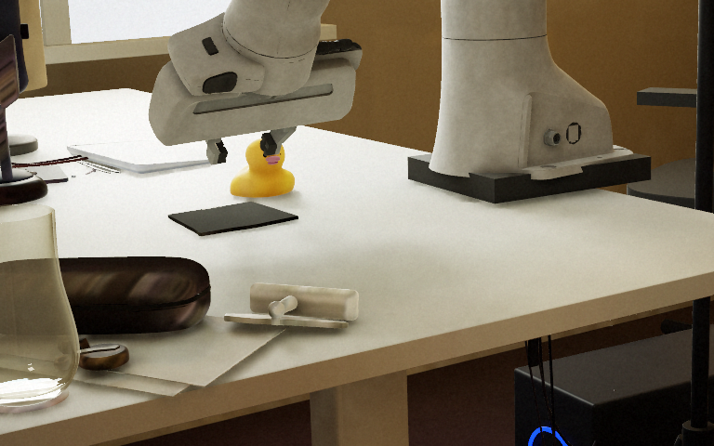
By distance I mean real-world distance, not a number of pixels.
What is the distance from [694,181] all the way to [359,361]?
1988 millimetres

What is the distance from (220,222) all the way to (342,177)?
0.268m

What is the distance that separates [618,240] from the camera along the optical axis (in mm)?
1187

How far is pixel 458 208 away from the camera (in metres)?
1.341

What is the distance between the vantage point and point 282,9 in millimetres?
1141

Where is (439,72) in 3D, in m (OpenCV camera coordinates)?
(0.185, -0.340, 3.009)

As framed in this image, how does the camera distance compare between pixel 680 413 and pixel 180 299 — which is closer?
pixel 180 299

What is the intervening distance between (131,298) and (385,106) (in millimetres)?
2056

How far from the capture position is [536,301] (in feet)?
3.301

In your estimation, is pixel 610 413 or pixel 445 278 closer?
pixel 445 278

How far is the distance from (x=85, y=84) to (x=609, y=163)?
1421 mm

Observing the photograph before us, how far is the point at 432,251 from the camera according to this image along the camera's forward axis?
117.1cm

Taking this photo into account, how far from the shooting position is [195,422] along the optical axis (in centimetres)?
281.4

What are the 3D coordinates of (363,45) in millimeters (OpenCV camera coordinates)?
(15, -383, 2892)

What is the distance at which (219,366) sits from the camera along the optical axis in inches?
34.13

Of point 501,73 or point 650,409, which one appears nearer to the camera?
point 501,73

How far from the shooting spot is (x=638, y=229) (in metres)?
1.223
